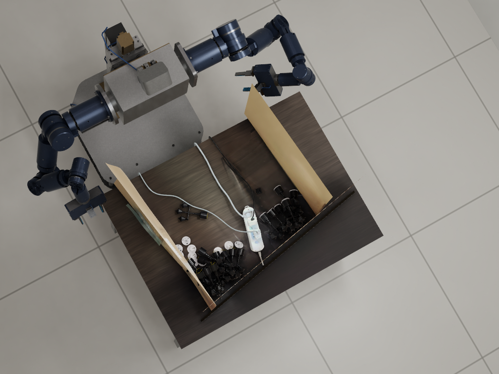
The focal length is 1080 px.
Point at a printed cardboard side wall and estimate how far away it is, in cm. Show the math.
Pixel: (127, 185)
Edge pixels: (108, 164), (215, 306)
Size in pixels = sqrt((215 - 108)^2 + (306 - 164)^2) = 178 px
Physical size: about 75.8 cm
Distance from the camera = focal length * physical size / size in pixels = 1080 * 75.8 / 178 = 459.9 cm
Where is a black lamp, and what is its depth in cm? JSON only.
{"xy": [285, 202], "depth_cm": 467.9}
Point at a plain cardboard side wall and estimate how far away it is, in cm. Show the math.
Pixel: (309, 177)
Edge pixels: (248, 98), (324, 206)
Size in pixels = sqrt((324 - 248)^2 + (206 - 98)^2) = 132 px
Physical size: about 56.0 cm
Distance from the camera = focal length * physical size / size in pixels = 1080 * 56.0 / 132 = 458.2 cm
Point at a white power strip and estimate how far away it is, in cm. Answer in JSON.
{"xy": [257, 247], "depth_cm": 467.9}
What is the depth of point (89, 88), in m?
5.118
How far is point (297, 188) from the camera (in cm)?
477.0
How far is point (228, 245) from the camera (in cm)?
468.5
